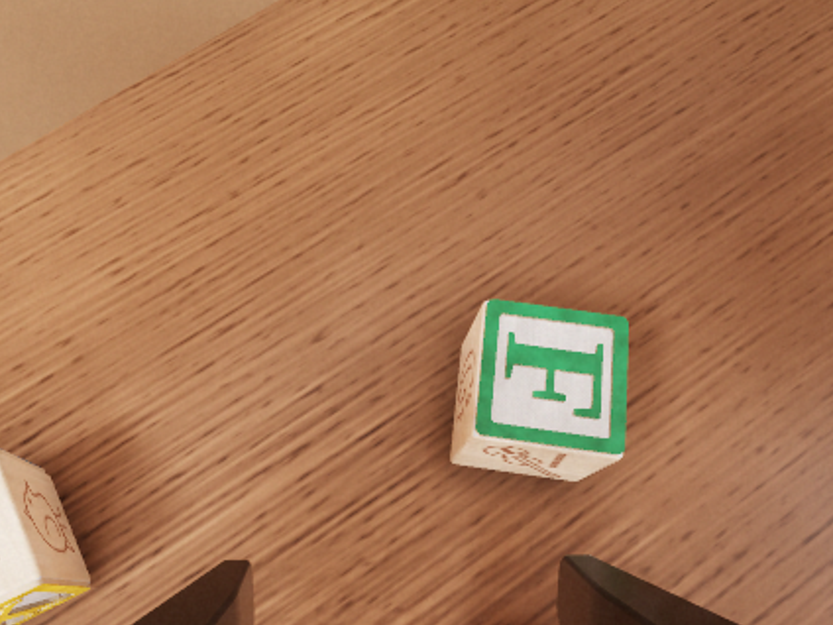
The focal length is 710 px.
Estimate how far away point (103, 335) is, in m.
0.18
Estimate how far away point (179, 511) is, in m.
0.16
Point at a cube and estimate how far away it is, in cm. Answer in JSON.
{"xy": [570, 423], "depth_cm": 13.9}
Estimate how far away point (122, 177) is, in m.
0.19
